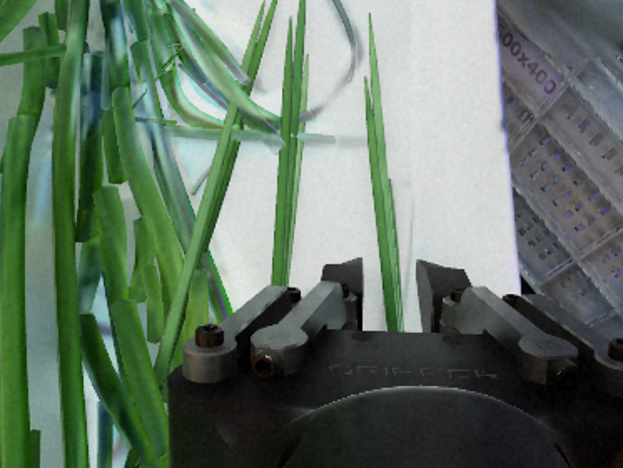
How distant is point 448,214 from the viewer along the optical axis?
23.2 centimetres

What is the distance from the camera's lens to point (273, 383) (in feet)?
0.387

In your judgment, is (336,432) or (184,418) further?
(184,418)

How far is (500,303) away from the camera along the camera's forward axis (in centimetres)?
14.2

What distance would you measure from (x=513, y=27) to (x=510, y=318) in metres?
0.435

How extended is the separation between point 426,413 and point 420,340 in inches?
2.16

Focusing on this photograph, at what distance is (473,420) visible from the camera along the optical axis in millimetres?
82

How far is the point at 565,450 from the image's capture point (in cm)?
9.6

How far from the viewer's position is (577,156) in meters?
0.522

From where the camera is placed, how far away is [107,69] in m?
0.259

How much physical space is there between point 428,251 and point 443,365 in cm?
12.0

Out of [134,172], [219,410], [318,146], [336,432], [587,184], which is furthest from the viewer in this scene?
[587,184]

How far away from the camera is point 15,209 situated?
0.710ft

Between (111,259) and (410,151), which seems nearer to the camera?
(111,259)

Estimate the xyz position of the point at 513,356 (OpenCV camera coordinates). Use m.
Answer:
(0.042, 0.025, 0.129)

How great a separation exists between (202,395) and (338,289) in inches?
1.96

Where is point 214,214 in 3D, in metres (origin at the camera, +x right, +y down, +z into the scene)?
(-0.036, -0.007, 0.238)

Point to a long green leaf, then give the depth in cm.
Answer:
[384, 228], 24.4 cm
